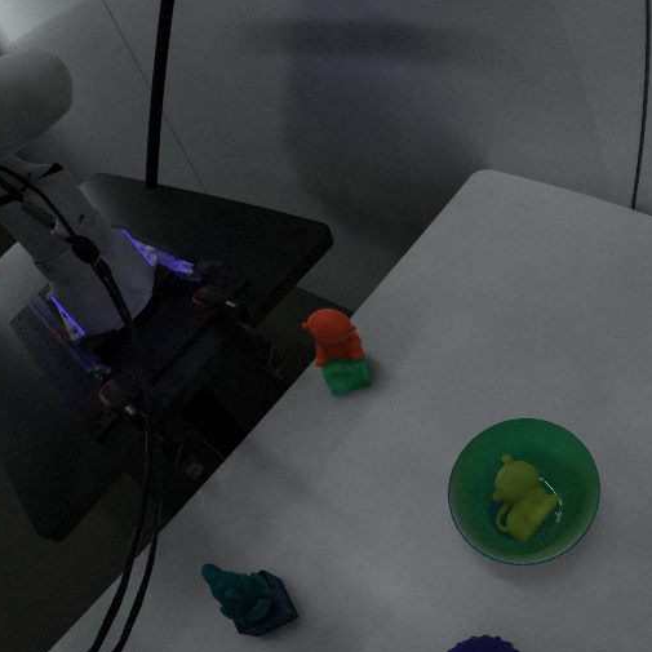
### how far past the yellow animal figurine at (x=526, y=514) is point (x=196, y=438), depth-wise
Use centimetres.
88.3 cm

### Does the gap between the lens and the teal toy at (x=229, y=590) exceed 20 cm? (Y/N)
Y

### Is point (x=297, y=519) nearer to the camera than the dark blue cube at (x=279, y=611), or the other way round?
the dark blue cube at (x=279, y=611)

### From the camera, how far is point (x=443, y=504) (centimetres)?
50.3 cm

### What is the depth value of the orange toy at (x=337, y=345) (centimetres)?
58.1 cm

